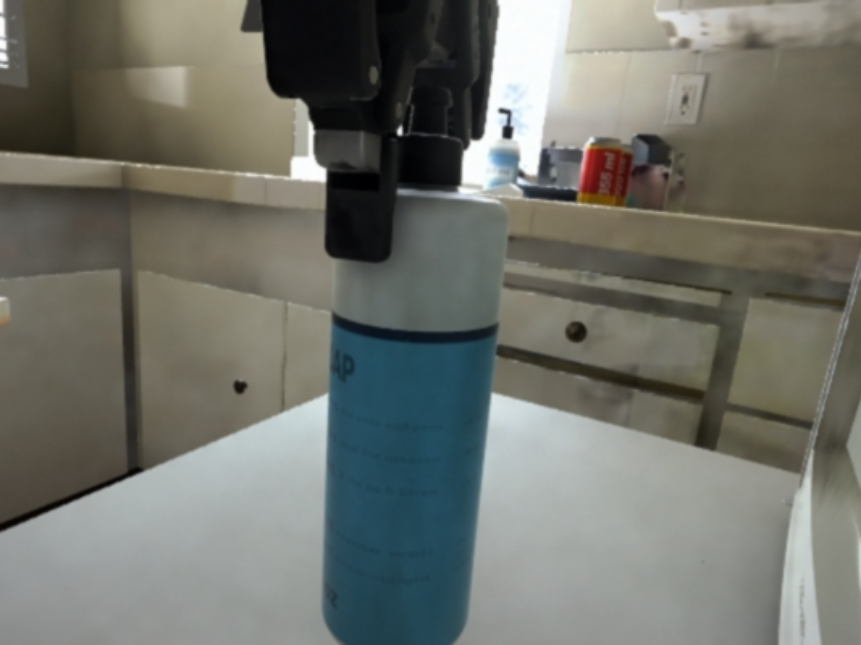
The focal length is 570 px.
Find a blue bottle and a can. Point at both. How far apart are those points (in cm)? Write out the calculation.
Blue bottle: at (435, 322), depth ≈ 18.4 cm
Can: at (606, 173), depth ≈ 98.3 cm
Offset in the image plane ≈ 41.0 cm
Depth offset = 98.3 − 18.4 = 79.9 cm
Total distance = √(offset in the image plane² + depth offset²) = √(41.0² + 79.9²) = 89.8 cm
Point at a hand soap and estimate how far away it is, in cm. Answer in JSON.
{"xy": [504, 162], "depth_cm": 118.0}
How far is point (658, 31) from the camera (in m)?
1.305
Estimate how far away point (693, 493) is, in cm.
45.5
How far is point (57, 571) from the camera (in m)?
0.309
